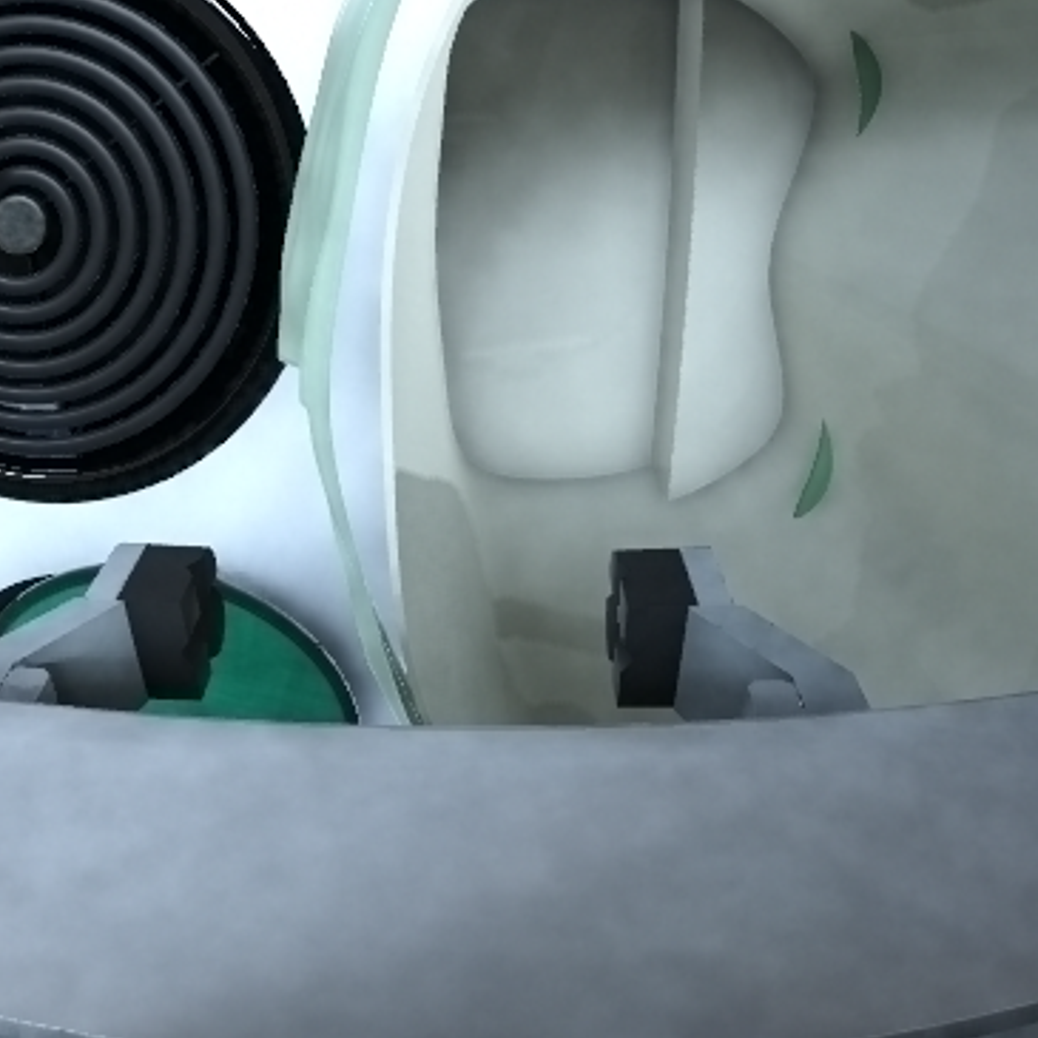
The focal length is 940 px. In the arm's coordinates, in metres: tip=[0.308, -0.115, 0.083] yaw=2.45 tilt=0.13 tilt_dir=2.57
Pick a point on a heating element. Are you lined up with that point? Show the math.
Heating element: pixel (24, 231)
Going straight down, the gripper lands at: (396, 426)
Offset right in the picture: about -0.142 m
Offset up in the picture: about 0.013 m
Picture right, in the arm's axes = (cos(yaw), sin(yaw)) = (cos(2.45), sin(2.45)) = (-0.770, 0.638)
Picture up, in the arm's axes = (-sin(yaw), cos(yaw)) = (-0.638, -0.770)
Move = offset right * picture right + offset up * picture up = -0.142 * (-0.770, 0.638) + 0.013 * (-0.638, -0.770) = (0.101, -0.101) m
Target = tip + move = (0.308, -0.115) + (0.101, -0.101) = (0.409, -0.216) m
Distance to move = sqrt(0.101^2 + (-0.101)^2) = 0.143 m
Lined up (within 0.02 m)? 0.143 >= 0.02, so no
